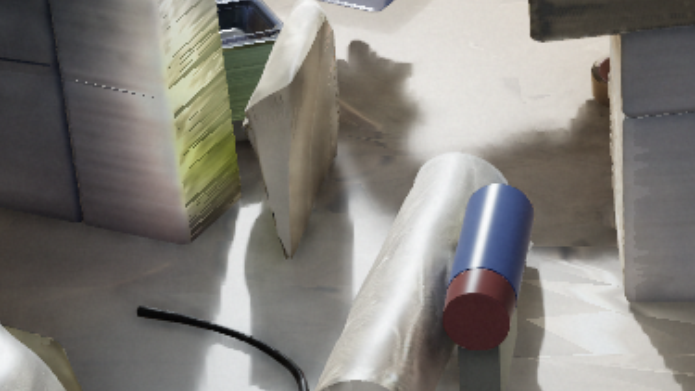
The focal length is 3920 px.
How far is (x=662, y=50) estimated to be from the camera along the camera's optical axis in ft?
9.98

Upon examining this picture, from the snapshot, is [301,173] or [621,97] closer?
[621,97]

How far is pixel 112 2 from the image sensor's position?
125.55 inches

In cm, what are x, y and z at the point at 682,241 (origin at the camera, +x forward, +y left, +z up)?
(311.9, -26.7, -3.7)

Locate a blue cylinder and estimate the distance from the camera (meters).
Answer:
[479, 291], 2.941 meters

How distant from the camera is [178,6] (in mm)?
3207

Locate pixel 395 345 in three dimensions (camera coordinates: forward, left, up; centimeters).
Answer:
(293.4, -3.6, -11.2)

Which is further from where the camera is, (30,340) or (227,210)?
(227,210)

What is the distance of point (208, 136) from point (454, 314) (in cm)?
40.8

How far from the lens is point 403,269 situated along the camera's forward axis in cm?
303.8

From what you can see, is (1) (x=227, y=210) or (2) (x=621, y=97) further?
(1) (x=227, y=210)

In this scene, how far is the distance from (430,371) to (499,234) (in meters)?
0.13

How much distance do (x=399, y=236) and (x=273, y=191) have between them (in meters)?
0.16

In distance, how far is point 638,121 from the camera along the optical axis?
10.072 ft

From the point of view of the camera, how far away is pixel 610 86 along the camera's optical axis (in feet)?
10.56

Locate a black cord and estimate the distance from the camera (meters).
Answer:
(301, 378), 3.045 meters

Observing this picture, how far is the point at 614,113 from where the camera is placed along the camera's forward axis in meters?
3.18

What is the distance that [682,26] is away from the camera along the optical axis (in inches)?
119.48

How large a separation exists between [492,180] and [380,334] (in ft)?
0.98
